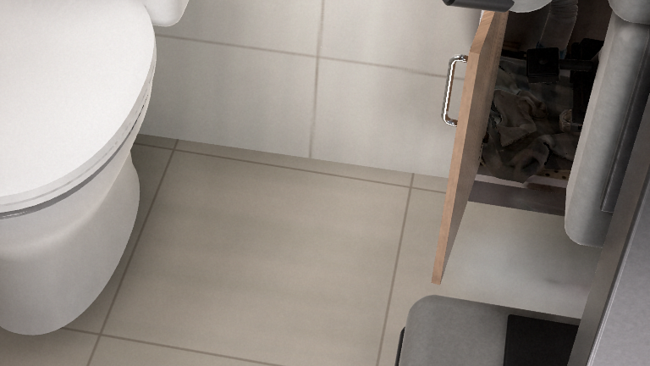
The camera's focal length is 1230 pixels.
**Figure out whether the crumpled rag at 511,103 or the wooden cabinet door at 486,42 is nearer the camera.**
That would be the wooden cabinet door.

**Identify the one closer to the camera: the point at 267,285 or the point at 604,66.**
The point at 604,66 is the nearer one.

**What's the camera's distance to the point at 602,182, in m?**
That's 1.22 metres.

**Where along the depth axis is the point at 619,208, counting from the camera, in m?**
1.15 metres from the camera.

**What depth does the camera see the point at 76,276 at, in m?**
About 1.89 metres from the camera.

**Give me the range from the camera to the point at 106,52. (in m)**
Depth: 1.72 metres.

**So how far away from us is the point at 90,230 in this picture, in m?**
The camera is 1.88 metres from the point at 90,230.

